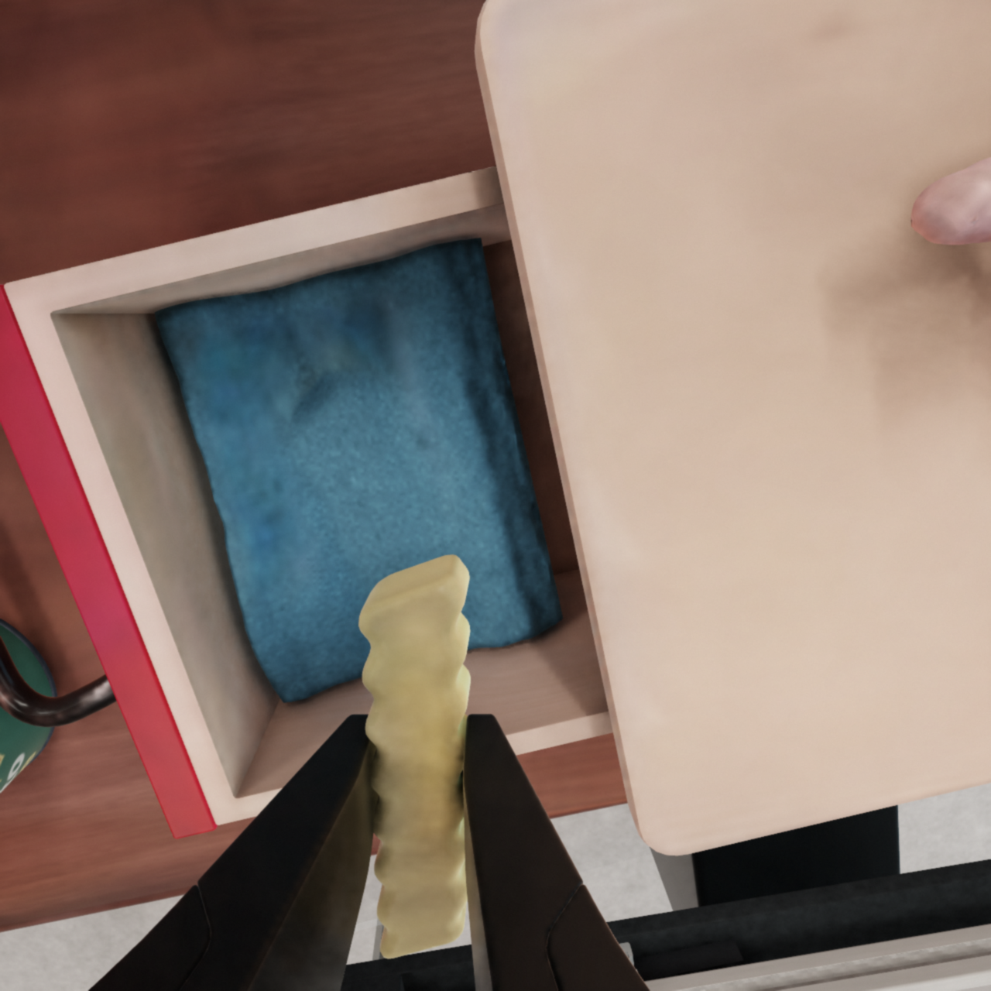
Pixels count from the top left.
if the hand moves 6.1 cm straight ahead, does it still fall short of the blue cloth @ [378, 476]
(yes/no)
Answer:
Yes
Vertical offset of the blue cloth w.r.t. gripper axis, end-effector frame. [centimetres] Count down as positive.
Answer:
-1
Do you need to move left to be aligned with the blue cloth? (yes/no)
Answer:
Yes
